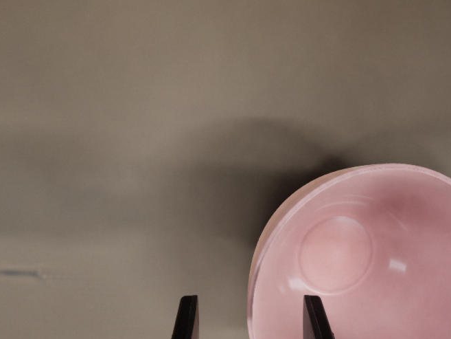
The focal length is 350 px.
- how much do we shift the wrist sideways to center the fingers on the spot at pixel 117,124
- Left: 7 centimetres.
- Would you say the spot at pixel 222,45 is less than 30 centimetres from the gripper's fingertips?
- Yes.
- As viewed from the wrist camera, by how much is the spot at pixel 117,124 above or below the gripper's line?
- Up: 7 centimetres.
